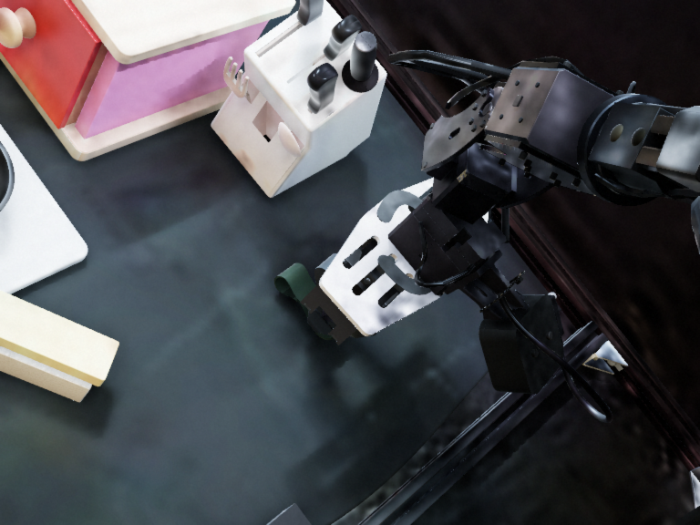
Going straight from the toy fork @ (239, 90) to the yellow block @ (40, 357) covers 215 millimetres.
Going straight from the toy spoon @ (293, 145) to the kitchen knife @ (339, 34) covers 82 millimetres.
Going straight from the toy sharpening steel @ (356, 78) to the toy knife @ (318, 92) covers 47 millimetres.
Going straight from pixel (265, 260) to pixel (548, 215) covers 265 millimetres.
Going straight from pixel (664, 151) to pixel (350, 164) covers 439 millimetres.
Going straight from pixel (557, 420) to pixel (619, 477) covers 65 millimetres.
